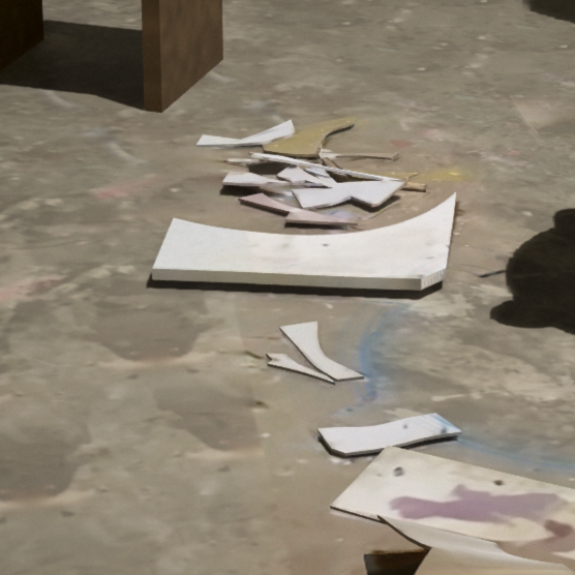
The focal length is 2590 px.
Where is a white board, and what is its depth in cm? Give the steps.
Position in the image: (206, 255)
Opposite edges: (153, 267), (450, 240)
Size in pixels = sqrt((450 - 153)^2 + (267 - 240)^2) = 298 px
True size: about 29.8 cm
Distance = focal length * true size / size in pixels = 2590 * 29.8 / 298 = 259.0 cm
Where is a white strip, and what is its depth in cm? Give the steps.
Position in the image: (398, 431)
Opposite edges: (325, 443), (454, 426)
Size in pixels = sqrt((454 - 325)^2 + (443 - 426)^2) = 130 px
True size: about 11.5 cm
Distance = focal length * true size / size in pixels = 2590 * 11.5 / 130 = 229.1 cm
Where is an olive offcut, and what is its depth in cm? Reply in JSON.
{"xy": [299, 145], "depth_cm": 286.4}
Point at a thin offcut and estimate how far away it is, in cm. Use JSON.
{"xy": [295, 367], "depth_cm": 235.9}
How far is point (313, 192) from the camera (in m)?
2.736
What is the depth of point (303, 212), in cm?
268.2
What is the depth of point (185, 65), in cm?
303.5
